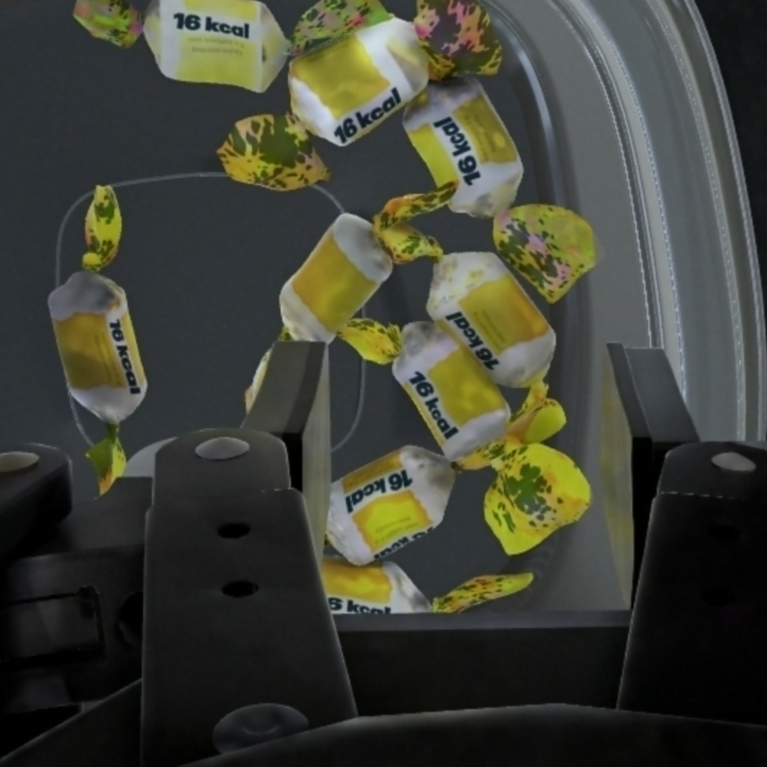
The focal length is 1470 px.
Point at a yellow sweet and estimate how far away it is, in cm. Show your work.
Location: (107, 332)
Edges: (58, 346), (134, 334)
Span in pixels = √((134 - 58)² + (346 - 334)²) = 77 px
Physical span ≈ 1.3 cm
Depth = focal length · physical span / span in pixels = 1470 · 1.3 / 77 = 24.8 cm
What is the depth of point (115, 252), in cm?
25.7
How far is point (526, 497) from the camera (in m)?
0.259
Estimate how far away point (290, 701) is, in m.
0.085
